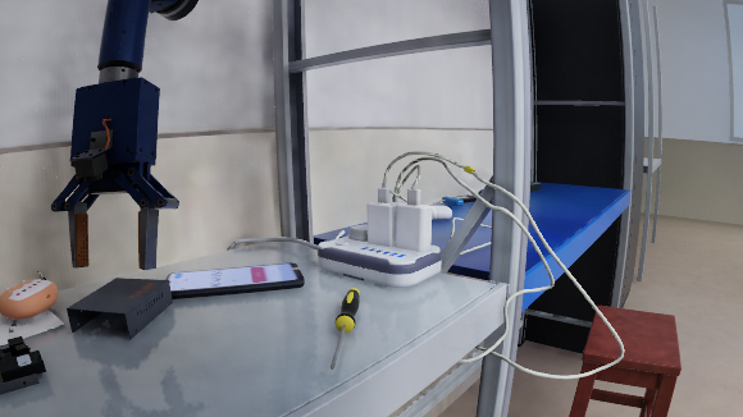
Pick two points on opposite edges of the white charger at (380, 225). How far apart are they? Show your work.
Physical span: about 7.2 cm
Endpoints: (378, 245), (384, 188)
Span in the image = sqrt((384 - 378)^2 + (245 - 188)^2) = 57 px
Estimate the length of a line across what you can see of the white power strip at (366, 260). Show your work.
Physical span: about 15.4 cm
Endpoints: (317, 255), (440, 269)
Span in the image = sqrt((440 - 317)^2 + (269 - 255)^2) = 124 px
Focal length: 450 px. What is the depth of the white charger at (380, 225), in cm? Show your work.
Distance from the camera = focal length * physical span / span in the image = 450 * 7.2 / 57 = 56.8 cm
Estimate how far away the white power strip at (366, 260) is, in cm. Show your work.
Distance from the camera = focal length * physical span / span in the image = 450 * 15.4 / 124 = 55.9 cm
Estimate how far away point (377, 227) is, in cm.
55.4
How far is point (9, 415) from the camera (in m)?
0.225
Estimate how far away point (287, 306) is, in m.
0.445
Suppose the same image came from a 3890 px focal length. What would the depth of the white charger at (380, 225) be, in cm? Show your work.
Distance from the camera = focal length * physical span / span in the image = 3890 * 7.2 / 57 = 491.4 cm
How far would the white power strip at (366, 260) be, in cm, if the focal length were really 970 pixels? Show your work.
Distance from the camera = focal length * physical span / span in the image = 970 * 15.4 / 124 = 120.5 cm
